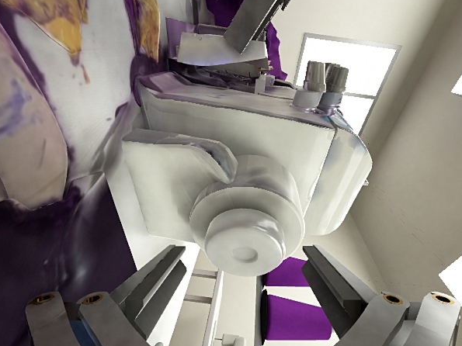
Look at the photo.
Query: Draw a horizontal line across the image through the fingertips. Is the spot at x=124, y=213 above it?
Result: Yes
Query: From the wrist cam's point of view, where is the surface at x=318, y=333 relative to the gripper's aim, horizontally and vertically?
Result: Right: 119 mm / down: 195 mm
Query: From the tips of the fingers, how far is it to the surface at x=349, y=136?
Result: 134 mm
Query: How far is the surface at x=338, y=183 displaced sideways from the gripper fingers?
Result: Right: 96 mm
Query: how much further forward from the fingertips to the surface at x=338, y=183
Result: 52 mm
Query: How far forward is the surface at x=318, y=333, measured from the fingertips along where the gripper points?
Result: 137 mm
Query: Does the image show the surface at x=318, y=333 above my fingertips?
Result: No
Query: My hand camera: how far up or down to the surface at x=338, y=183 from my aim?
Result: Up: 50 mm
